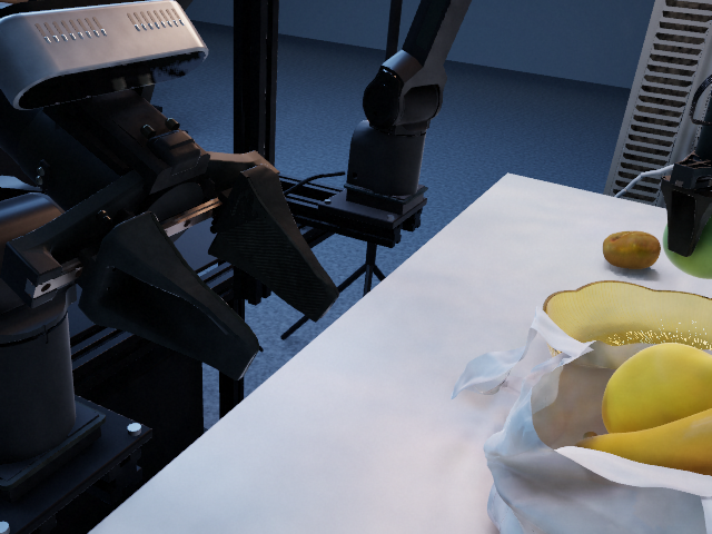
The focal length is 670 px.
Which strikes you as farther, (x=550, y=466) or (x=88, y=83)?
(x=550, y=466)

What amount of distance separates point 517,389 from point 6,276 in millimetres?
410

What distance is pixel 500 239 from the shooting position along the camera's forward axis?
0.888 meters

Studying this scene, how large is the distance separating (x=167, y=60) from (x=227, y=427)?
327 millimetres

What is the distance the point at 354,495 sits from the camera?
456mm

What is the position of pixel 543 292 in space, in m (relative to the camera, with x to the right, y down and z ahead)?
(0.213, 0.028, 0.759)

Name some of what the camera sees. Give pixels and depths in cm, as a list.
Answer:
- brown oval produce [633,254]: 80.9 cm

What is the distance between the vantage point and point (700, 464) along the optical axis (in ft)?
1.059

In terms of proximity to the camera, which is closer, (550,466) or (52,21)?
(52,21)

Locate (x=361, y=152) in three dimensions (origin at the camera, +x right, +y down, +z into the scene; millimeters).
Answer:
(7, -151, 887)

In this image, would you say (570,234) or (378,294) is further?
(570,234)

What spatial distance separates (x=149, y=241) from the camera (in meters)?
0.258

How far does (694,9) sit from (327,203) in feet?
2.481

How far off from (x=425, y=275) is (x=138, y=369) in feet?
1.431

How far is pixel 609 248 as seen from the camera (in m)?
0.823

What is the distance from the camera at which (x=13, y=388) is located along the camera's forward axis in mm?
381

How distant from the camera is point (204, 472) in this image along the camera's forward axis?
0.464 meters

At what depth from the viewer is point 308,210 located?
0.927 metres
